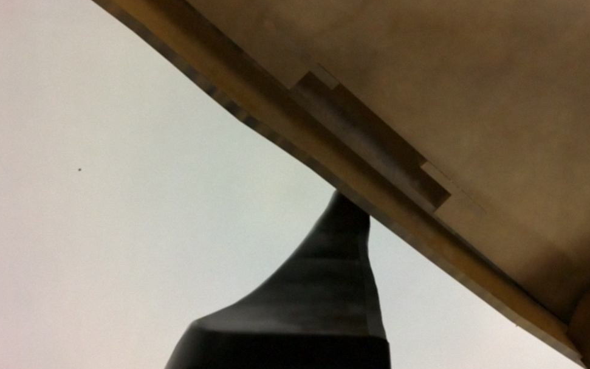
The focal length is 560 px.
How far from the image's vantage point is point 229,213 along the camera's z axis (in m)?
0.226

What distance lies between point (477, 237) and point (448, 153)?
0.018 metres

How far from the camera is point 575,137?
0.310ft

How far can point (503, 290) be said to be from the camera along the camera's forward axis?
10.0cm

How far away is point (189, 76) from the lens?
7.9 centimetres

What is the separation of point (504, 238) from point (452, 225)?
0.40 inches

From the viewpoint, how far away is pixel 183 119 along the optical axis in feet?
0.692

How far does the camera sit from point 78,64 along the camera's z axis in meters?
0.203

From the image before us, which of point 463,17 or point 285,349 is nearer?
point 285,349

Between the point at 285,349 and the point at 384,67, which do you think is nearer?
the point at 285,349

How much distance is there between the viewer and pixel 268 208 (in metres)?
0.225

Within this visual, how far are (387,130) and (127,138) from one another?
0.128 metres

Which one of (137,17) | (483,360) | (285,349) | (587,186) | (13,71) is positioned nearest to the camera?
(285,349)

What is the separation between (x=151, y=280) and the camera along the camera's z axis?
23.7 centimetres

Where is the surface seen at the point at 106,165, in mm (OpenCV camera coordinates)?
(-73, -7, 218)

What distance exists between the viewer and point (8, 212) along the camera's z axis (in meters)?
0.225

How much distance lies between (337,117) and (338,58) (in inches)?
0.46

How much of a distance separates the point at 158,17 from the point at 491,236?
6.8 centimetres

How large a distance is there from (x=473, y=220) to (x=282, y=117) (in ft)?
0.128

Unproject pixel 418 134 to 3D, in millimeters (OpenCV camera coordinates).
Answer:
(21, -8, 94)

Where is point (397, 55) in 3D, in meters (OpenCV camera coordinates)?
(0.016, -0.020, 0.089)

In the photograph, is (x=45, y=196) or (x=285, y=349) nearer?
(x=285, y=349)

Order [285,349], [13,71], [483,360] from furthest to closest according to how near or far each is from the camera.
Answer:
[483,360], [13,71], [285,349]
